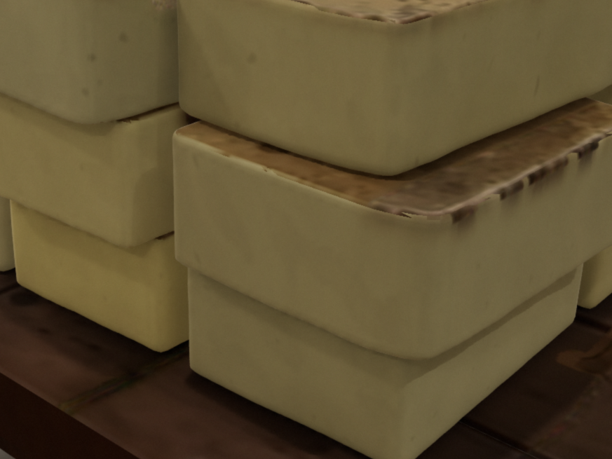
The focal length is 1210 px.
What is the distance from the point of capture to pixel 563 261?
0.411m

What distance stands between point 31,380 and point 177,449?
0.070 meters

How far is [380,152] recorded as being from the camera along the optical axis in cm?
36.2

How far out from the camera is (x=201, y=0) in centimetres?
38.8

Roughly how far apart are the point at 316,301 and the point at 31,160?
0.133 metres

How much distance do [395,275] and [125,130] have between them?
0.368 ft

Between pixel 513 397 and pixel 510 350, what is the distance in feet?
0.055

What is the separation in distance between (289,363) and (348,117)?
0.305 feet

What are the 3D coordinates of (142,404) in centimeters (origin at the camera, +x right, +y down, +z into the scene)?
(-5.8, 6.2, 42.5)

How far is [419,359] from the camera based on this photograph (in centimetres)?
36.2

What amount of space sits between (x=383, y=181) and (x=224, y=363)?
4.09 inches

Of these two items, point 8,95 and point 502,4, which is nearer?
point 502,4

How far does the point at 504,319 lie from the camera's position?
16.80 inches

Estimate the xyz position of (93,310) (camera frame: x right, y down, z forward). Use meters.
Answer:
(-0.083, 0.032, 0.472)

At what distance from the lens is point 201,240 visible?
40.2 cm

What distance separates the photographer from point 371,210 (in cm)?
34.8

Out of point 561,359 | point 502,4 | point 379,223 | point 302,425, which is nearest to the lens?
point 379,223

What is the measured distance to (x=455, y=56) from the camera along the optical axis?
368mm

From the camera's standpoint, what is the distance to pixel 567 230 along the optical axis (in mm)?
406

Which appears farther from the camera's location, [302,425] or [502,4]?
[302,425]

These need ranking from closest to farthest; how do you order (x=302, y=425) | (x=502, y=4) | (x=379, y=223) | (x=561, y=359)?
(x=379, y=223) < (x=502, y=4) < (x=302, y=425) < (x=561, y=359)

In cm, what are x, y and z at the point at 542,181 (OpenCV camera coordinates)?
(7.3, -1.5, 38.0)

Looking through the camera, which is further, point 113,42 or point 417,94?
point 113,42
